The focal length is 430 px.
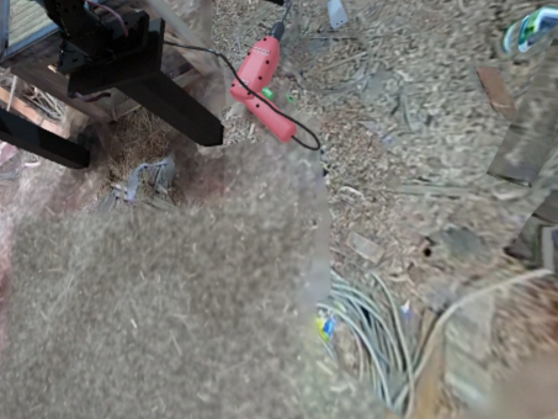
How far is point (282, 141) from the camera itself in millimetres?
962

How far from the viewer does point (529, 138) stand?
0.732 meters

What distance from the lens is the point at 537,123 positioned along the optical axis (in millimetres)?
733

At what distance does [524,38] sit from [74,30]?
29.43 inches

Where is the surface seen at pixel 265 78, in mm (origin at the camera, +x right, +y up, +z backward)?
(-34, 299, -990)

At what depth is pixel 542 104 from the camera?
29.03 inches

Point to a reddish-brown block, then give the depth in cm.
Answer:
(499, 94), 79.6 cm

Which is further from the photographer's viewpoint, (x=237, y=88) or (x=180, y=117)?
(x=237, y=88)

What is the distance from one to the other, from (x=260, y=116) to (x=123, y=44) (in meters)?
0.348

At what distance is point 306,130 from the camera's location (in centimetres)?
94.9

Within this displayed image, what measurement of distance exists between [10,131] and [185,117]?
0.467m

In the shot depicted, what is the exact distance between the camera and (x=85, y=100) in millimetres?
707

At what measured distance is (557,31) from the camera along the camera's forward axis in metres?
0.758

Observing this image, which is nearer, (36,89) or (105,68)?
(105,68)

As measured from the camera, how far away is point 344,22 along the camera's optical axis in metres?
0.998

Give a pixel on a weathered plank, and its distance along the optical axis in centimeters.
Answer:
[552, 88], 73.7 centimeters

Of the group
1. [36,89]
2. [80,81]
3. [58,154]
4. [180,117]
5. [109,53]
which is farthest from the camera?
[36,89]

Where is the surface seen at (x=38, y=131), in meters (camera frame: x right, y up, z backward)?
(-0.630, 0.205, -1.085)

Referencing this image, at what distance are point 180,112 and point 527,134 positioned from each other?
636 millimetres
